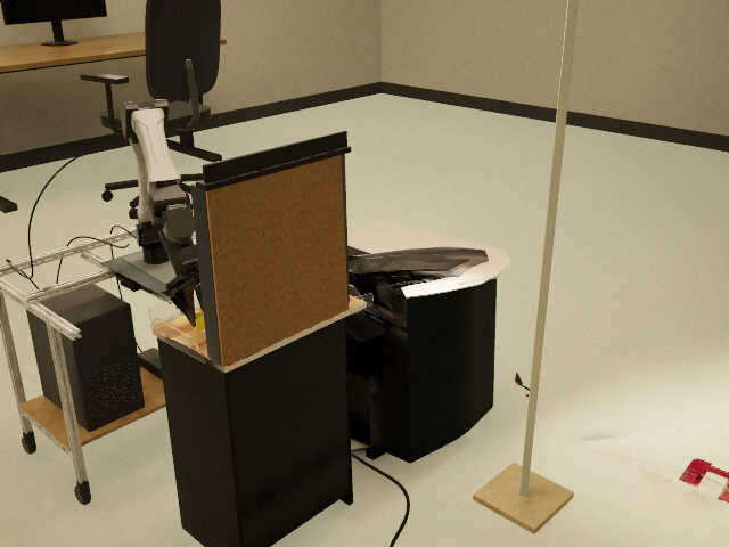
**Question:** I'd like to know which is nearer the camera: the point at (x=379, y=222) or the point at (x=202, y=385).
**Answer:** The point at (x=202, y=385).

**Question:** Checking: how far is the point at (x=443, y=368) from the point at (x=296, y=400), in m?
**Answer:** 0.52 m.

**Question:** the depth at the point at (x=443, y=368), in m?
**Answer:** 2.04 m.

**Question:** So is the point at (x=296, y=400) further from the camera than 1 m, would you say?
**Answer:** Yes.

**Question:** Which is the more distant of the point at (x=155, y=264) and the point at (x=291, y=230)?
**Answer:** The point at (x=155, y=264).

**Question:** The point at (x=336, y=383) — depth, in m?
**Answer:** 1.75 m.

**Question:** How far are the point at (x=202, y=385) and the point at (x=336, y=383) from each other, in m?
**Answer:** 0.32 m.

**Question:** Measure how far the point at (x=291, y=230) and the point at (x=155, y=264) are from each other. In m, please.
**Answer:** 0.51 m.

